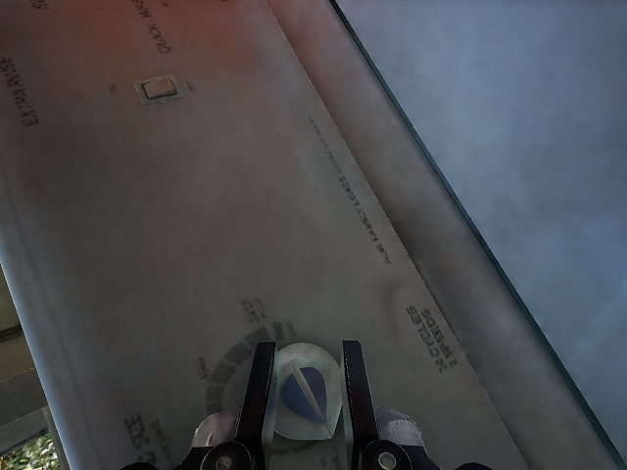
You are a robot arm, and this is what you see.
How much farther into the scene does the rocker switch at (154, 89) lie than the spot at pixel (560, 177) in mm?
31
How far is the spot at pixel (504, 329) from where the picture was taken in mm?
171
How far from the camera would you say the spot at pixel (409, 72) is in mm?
172
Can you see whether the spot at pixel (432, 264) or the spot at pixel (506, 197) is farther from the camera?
spot at pixel (432, 264)
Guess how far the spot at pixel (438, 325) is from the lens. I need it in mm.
176
